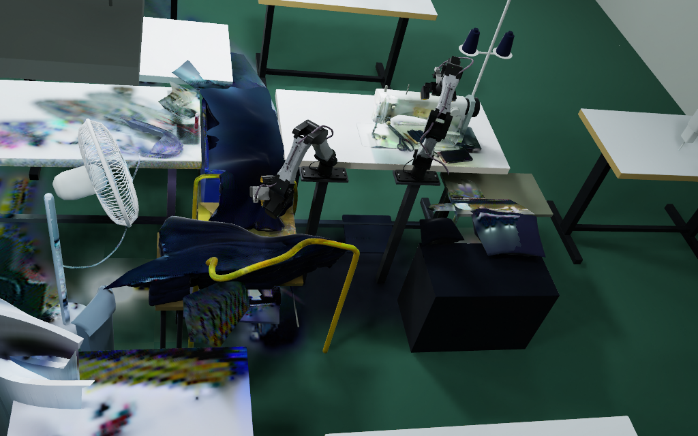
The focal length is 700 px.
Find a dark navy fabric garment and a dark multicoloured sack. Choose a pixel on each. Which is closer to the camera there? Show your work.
Dark navy fabric garment: at (247, 129), depth: about 320.0 cm
Dark multicoloured sack: at (204, 321), depth: about 255.5 cm
Compare the depths: 255.5 < 320.0
Answer: dark multicoloured sack
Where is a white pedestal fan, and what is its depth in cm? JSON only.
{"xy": [88, 179], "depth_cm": 255.2}
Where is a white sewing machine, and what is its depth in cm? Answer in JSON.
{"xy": [390, 101], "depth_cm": 317.0}
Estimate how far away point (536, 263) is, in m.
3.383
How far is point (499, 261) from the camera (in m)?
3.346
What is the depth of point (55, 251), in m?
2.766
